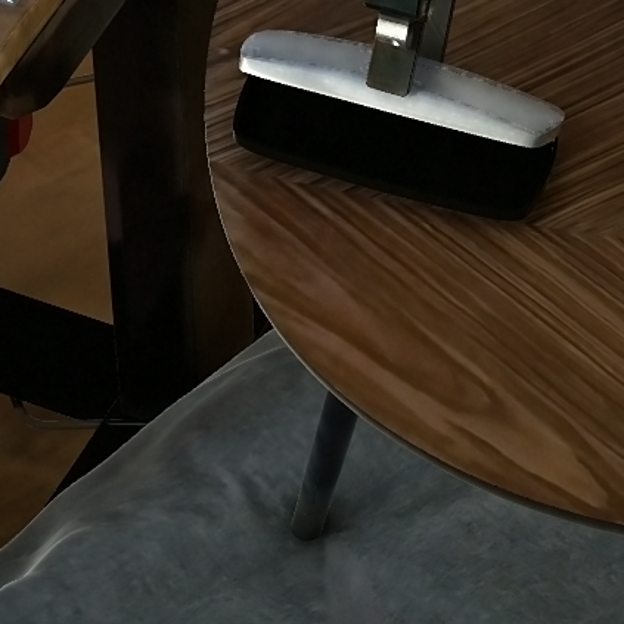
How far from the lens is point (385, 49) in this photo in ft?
5.43

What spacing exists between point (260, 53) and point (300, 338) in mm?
144

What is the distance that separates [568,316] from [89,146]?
1590 mm

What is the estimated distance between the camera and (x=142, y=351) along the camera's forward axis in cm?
268.1

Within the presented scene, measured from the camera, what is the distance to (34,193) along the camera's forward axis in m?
3.16

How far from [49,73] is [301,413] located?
272mm

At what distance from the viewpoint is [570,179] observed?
1.71 metres

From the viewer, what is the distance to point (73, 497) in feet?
7.58

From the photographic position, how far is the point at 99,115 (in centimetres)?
251.5

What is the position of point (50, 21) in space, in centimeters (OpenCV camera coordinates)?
(-16.5, -18.3, 220.5)

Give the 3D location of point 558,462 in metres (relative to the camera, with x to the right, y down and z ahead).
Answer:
(0.112, 0.069, 1.593)

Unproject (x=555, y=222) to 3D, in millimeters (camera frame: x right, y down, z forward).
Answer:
(118, -44, 1690)

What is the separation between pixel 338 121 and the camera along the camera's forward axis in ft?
5.67

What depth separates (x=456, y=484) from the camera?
220.2 centimetres

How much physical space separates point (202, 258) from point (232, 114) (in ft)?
2.85

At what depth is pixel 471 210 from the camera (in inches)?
66.24

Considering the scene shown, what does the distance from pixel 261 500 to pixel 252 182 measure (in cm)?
53.5
